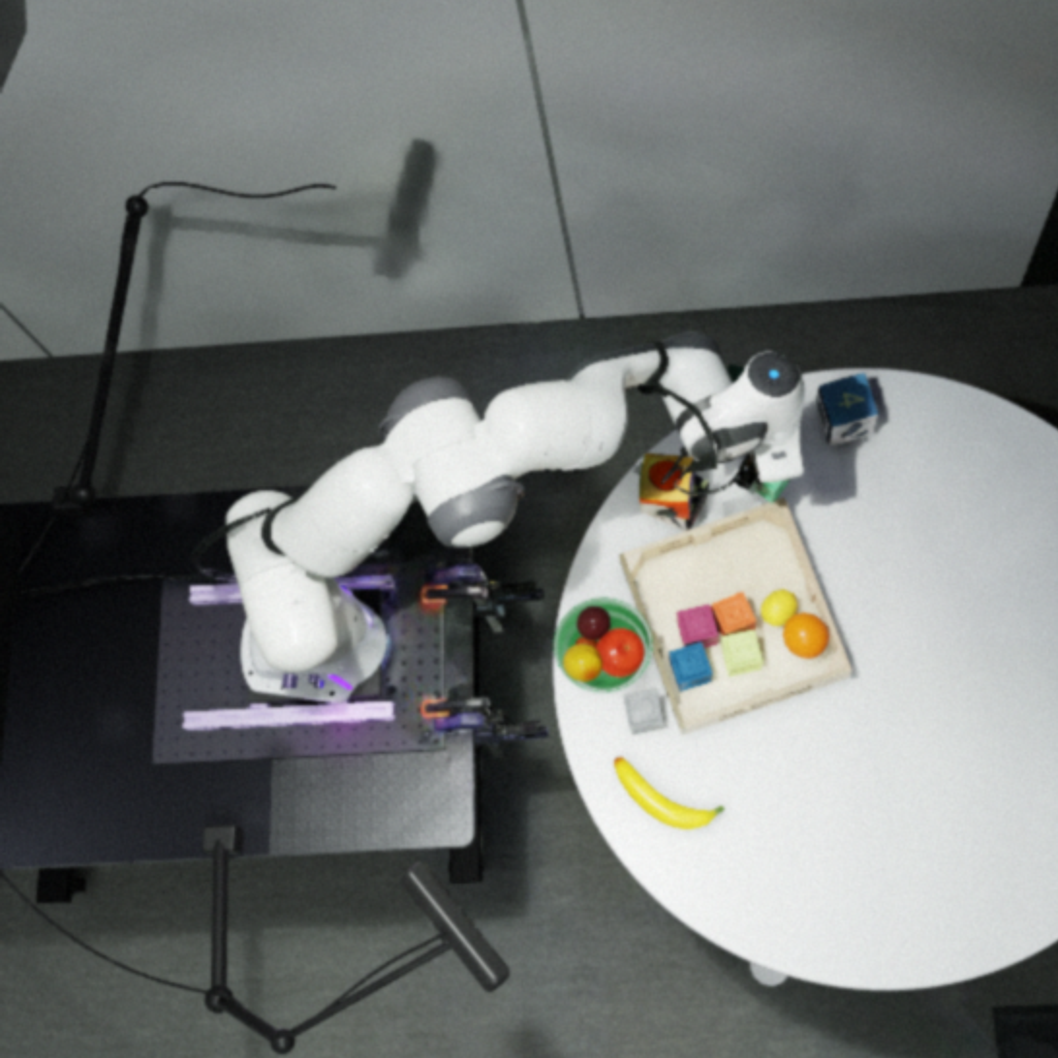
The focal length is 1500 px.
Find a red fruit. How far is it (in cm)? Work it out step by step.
Location: (624, 644)
Endpoints: (614, 627), (629, 676)
Span in the image = √((629 - 614)² + (676 - 627)²) = 51 px
Actual span ≈ 7.8 cm
Distance from the camera = focal length · actual span / span in the image = 1500 · 7.8 / 51 = 229.4 cm
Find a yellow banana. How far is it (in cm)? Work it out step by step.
Location: (671, 818)
Endpoints: (618, 778), (711, 823)
Span in the image = √((711 - 618)² + (823 - 778)²) = 103 px
Actual span ≈ 15.7 cm
Distance from the camera = focal length · actual span / span in the image = 1500 · 15.7 / 103 = 228.6 cm
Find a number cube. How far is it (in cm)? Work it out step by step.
Location: (851, 404)
Endpoints: (839, 379), (855, 439)
Span in the image = √((855 - 839)² + (439 - 379)²) = 62 px
Actual span ≈ 10.4 cm
Distance from the camera = focal length · actual span / span in the image = 1500 · 10.4 / 62 = 251.6 cm
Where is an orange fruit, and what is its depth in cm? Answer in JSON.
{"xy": [810, 640], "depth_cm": 230.2}
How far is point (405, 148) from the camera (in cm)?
270.2
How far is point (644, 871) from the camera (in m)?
2.284
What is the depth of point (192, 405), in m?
3.377
